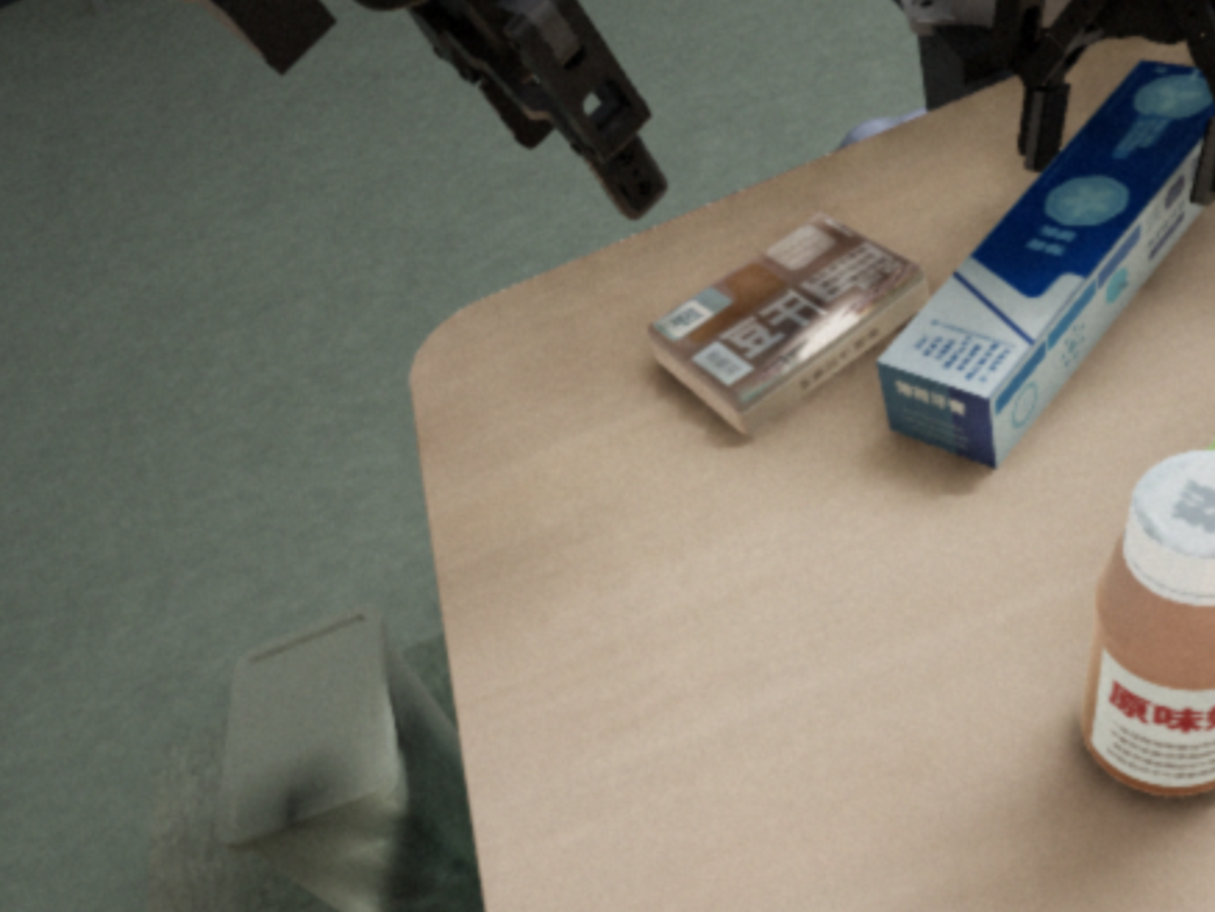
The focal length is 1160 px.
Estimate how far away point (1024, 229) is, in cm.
51.8
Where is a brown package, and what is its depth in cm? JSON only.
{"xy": [841, 304], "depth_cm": 55.2}
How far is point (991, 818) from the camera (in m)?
0.40
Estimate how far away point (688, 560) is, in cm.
51.6
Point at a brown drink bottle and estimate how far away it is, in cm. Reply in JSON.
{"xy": [1160, 699], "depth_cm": 34.5}
